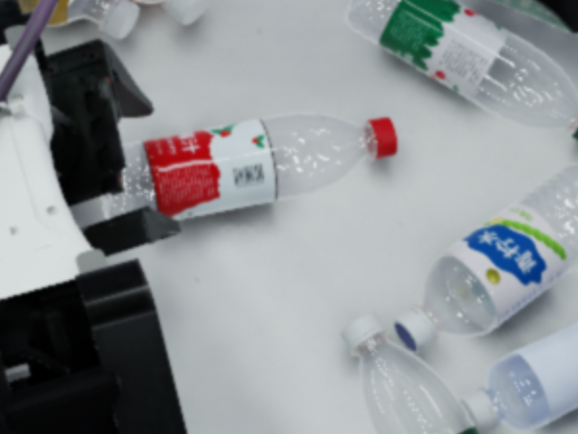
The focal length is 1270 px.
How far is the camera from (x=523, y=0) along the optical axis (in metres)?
0.984

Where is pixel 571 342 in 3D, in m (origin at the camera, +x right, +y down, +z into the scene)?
(0.206, 0.092, 0.921)

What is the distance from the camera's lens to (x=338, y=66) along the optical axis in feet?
3.429

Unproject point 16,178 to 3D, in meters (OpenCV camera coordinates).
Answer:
(-0.119, -0.017, 0.565)

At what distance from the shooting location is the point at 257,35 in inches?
41.27

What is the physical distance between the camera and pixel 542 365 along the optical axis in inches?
35.77

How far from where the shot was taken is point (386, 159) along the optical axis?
1.019 meters

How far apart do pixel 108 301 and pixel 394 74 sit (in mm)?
586

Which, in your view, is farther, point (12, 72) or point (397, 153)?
point (397, 153)

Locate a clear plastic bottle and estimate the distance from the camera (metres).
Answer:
[488,49], 0.992 metres

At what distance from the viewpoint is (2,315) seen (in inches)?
20.35

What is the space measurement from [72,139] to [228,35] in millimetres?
289

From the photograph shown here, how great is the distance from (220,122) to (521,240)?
25.9cm

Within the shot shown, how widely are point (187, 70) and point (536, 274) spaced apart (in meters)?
0.325

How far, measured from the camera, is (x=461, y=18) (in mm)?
1000

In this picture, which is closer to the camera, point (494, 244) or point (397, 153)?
point (494, 244)

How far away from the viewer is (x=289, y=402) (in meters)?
0.939

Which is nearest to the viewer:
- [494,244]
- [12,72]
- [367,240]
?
[12,72]
